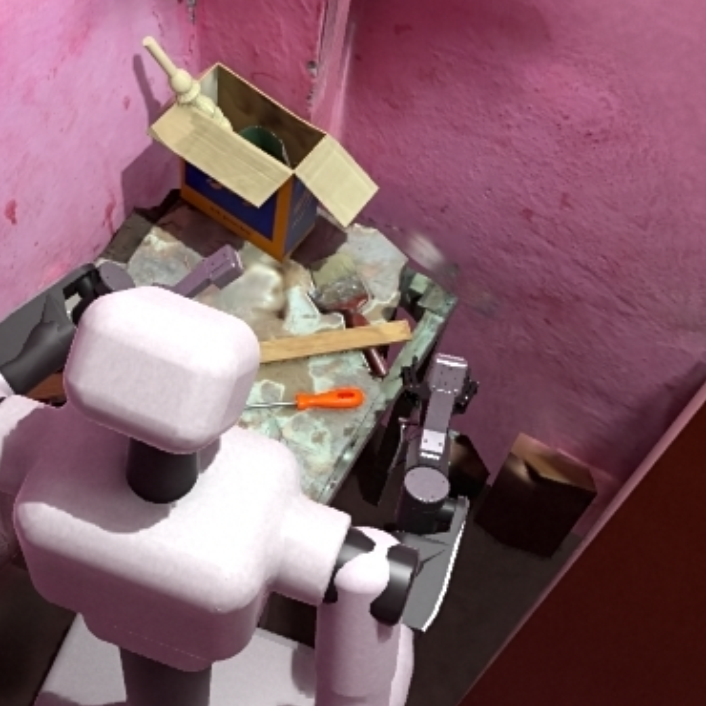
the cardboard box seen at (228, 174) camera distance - 6 ft.
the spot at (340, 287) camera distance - 6 ft.
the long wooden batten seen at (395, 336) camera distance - 6 ft.
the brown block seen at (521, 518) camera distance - 8 ft.
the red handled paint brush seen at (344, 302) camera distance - 6 ft.
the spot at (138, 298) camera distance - 3 ft.
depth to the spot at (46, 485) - 4 ft.
